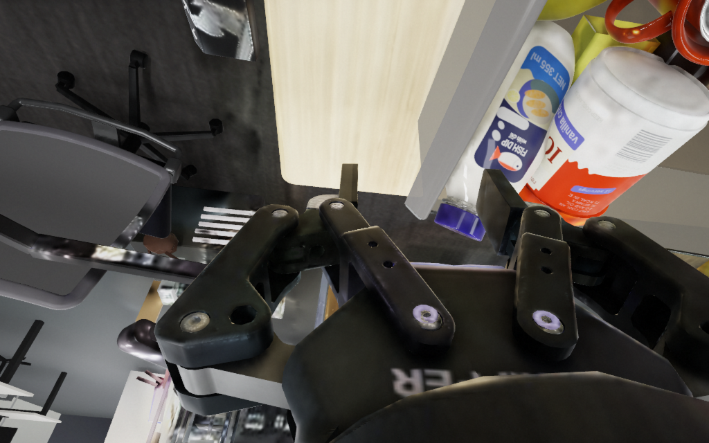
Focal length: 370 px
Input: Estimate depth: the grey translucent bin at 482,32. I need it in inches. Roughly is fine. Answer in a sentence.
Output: The camera sees the grey translucent bin at 482,32 at a depth of 8 in.
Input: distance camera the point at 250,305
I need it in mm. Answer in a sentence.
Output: From the viewpoint of this photo, the point at 250,305 is 83 mm away.
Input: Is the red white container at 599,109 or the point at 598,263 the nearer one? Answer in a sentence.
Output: Out of the red white container at 599,109 and the point at 598,263, closest to the camera is the point at 598,263.
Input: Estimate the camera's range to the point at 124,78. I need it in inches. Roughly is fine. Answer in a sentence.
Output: Measured from the camera, the point at 124,78 is 60 in away.
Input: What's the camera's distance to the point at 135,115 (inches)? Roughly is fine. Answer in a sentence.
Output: The point at 135,115 appears at a camera distance of 59 in.
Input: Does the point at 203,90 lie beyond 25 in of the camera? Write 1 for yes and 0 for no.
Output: 1
